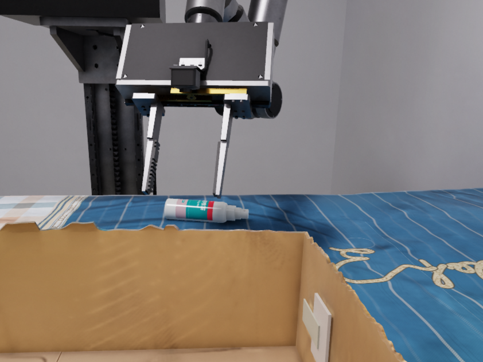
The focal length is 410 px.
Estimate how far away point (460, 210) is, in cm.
72.5
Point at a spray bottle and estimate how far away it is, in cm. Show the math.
Pixel: (217, 213)
Edges: (164, 208), (225, 212)
Apparent size = √((225 - 164)² + (212 - 208)²) = 61 px
True size ≈ 9.9 cm
Distance from the camera = focal length × true size / apparent size = 410 × 9.9 / 61 = 66.5 cm
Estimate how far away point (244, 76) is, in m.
0.402
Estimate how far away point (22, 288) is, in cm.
32.1
